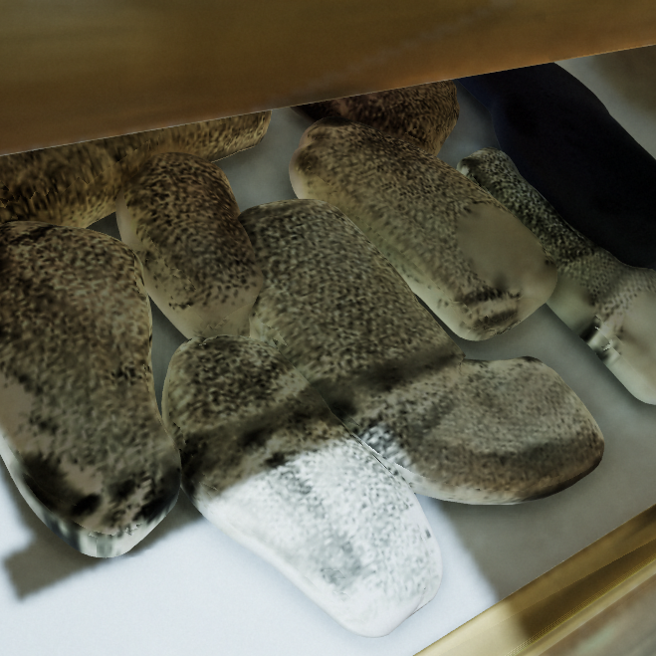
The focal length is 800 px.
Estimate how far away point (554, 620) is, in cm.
19.2
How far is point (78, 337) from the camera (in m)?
0.31
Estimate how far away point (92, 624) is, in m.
0.30
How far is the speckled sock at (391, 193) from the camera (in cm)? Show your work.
Physical size ≈ 15.9 cm
Endpoints: (311, 124), (531, 314)
Size in pixels = √((531 − 311)² + (314 − 124)²) = 291 px
Depth = focal length × physical size / size in pixels = 800 × 15.9 / 291 = 43.7 cm
